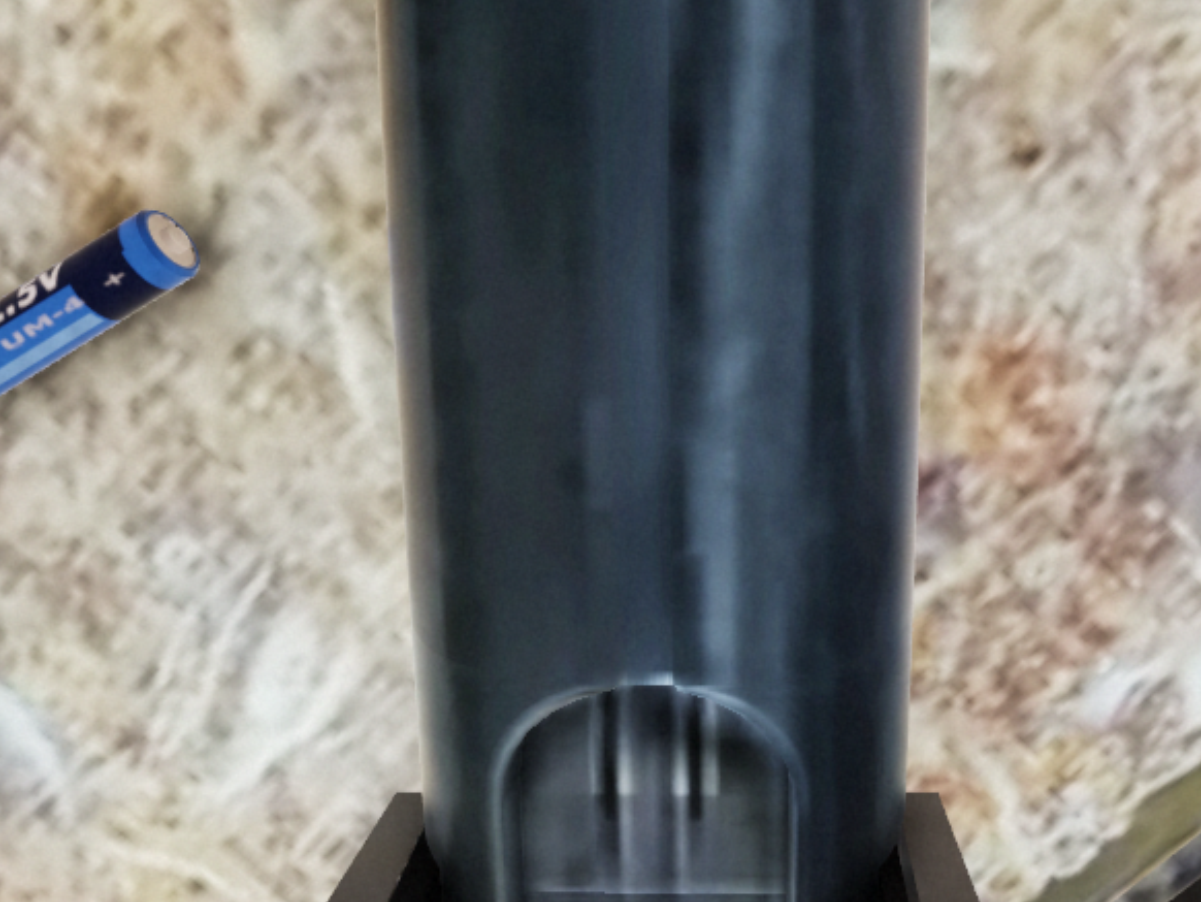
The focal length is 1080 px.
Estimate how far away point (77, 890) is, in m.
0.165
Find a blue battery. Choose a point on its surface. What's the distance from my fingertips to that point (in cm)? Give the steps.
Where the fingertips would meet: at (667, 860), depth ~ 10.5 cm
Blue battery: at (21, 339), depth ~ 13.7 cm
Ahead = object depth - fingertip depth = 13.7 - 10.5 = 3.2 cm
Right of the fingertips ~ -8.4 cm
Down from the fingertips ~ -5.0 cm
Total distance = sqrt(ahead**2 + right**2 + down**2) = sqrt(3.2**2 + (-8.4)**2 + (-5.0)**2) = 10.3 cm
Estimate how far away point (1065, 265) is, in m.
0.147
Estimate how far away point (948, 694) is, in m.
0.160
